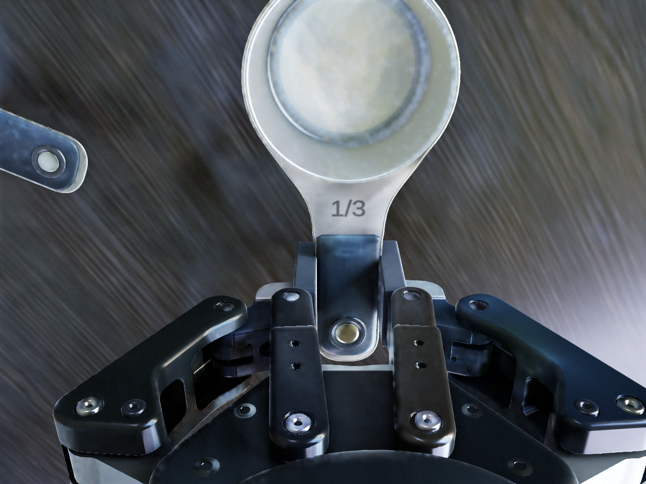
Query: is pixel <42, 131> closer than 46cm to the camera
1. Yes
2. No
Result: 1
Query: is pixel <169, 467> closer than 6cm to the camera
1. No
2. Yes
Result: 1
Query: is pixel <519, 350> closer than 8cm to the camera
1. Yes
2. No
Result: 2
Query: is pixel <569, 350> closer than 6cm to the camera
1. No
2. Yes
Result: 1
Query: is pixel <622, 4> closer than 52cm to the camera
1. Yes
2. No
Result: 1
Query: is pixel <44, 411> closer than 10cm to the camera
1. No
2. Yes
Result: 1
